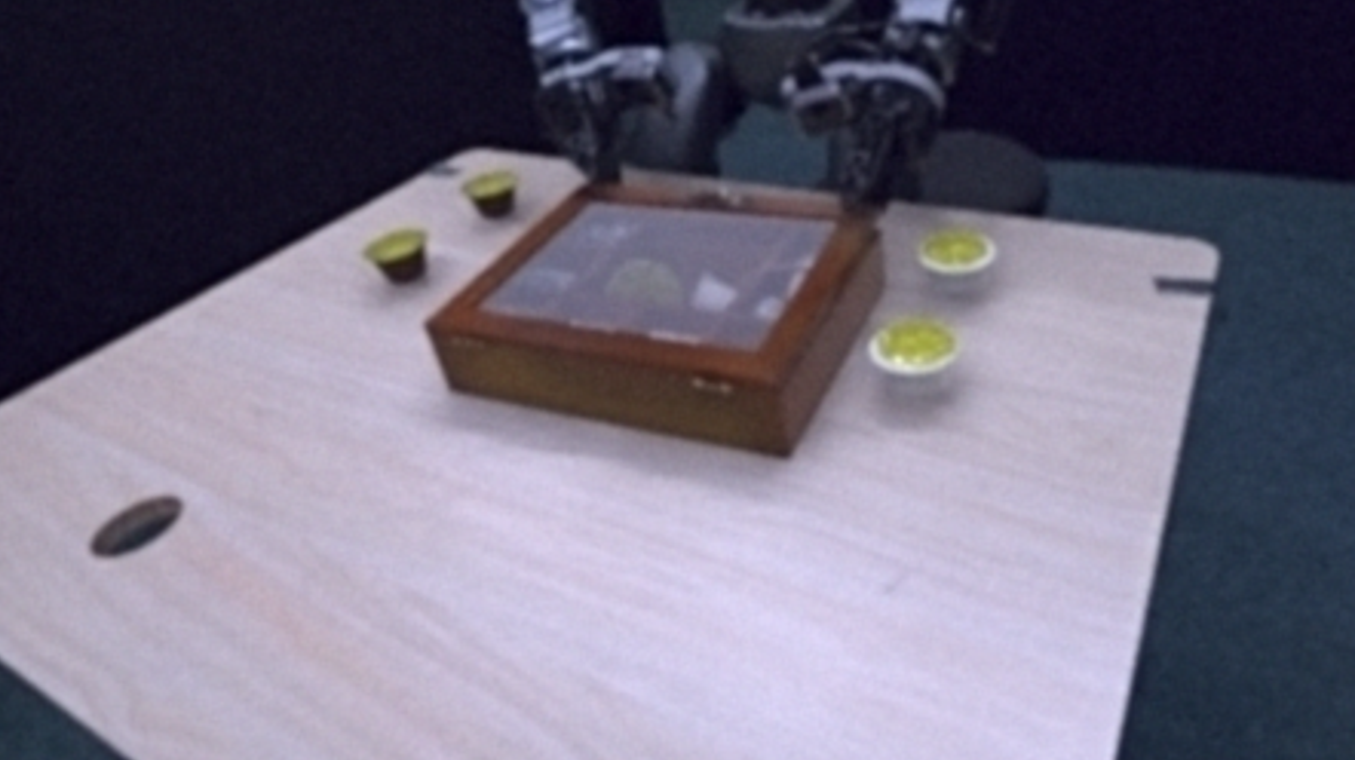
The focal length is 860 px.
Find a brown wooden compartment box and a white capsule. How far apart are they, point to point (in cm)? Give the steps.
Brown wooden compartment box: pixel (666, 271), depth ≈ 59.2 cm
White capsule: pixel (927, 350), depth ≈ 52.1 cm
Offset in the image plane ≈ 17.5 cm
Depth offset = 59.2 − 52.1 = 7.1 cm
Total distance = √(offset in the image plane² + depth offset²) = √(17.5² + 7.1²) = 18.9 cm
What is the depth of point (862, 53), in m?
0.91
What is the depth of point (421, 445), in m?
0.55
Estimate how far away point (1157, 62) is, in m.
2.01
